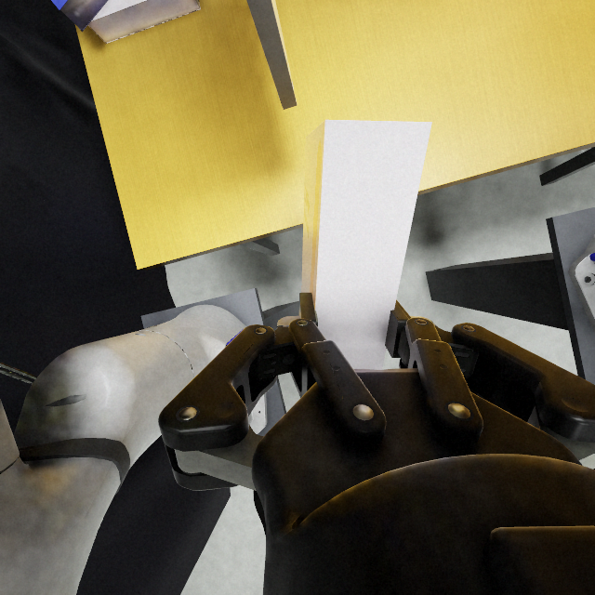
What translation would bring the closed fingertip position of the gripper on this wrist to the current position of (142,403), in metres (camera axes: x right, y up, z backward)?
(-0.152, -0.079, -0.051)

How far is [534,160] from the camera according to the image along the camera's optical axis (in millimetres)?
381

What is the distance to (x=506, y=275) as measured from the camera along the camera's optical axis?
1.873 ft

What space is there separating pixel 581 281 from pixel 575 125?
0.202 meters

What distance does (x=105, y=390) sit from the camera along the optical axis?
212 mm

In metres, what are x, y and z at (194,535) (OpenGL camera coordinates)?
(-0.356, -0.824, -0.980)

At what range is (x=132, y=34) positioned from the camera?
44.8 centimetres

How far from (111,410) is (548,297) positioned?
614 millimetres

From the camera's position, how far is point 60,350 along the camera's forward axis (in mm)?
716

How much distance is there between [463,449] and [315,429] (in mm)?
38

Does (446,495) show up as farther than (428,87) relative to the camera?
No

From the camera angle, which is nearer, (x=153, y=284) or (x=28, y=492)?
(x=28, y=492)

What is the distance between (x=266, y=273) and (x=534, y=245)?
1.020m

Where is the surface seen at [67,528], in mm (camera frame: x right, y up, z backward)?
(-123, -124, -151)

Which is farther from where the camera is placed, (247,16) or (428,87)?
(247,16)

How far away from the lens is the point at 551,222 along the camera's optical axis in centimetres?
36.9

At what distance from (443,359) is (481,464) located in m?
0.059

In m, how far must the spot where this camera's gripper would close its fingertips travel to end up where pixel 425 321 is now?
0.056

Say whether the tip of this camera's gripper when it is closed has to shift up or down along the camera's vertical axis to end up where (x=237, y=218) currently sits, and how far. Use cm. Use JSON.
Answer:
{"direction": "up", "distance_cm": 12.9}

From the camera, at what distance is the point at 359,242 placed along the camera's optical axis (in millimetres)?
129

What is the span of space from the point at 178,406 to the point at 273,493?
37 millimetres

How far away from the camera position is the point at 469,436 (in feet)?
0.232

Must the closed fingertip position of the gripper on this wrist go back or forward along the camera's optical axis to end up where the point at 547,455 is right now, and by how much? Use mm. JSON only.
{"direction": "back", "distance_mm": 104}

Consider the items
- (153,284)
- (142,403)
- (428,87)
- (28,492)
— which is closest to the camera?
(28,492)

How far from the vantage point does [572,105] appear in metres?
0.365

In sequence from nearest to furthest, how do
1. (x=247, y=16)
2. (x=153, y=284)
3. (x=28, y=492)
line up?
(x=28, y=492), (x=247, y=16), (x=153, y=284)

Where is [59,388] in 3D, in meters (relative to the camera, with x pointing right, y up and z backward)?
(-0.178, -0.068, -0.212)
